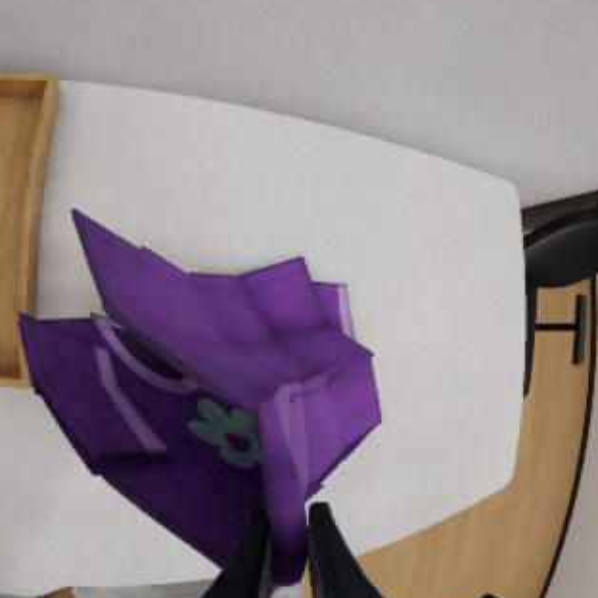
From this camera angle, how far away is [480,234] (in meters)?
0.58

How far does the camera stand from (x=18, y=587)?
27.1 cm

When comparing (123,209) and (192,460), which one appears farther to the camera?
(123,209)

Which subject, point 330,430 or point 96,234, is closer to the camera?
point 96,234

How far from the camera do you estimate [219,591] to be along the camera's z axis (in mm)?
75

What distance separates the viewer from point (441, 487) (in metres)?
0.54

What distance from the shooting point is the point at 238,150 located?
0.40m

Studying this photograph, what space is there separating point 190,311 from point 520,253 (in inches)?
24.40

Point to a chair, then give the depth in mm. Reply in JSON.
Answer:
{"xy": [577, 257], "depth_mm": 945}

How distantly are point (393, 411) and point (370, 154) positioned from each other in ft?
1.13

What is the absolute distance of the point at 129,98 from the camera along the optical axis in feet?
1.12

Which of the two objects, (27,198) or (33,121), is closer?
(27,198)

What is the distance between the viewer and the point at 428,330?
20.43 inches

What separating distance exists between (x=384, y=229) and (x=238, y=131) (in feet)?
0.73

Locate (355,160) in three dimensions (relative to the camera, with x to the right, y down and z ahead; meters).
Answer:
(0.074, -0.178, 0.468)

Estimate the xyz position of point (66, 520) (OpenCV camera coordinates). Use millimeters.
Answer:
(-239, 243, 309)

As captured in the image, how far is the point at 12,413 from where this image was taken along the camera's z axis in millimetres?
292

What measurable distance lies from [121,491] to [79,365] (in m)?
0.12
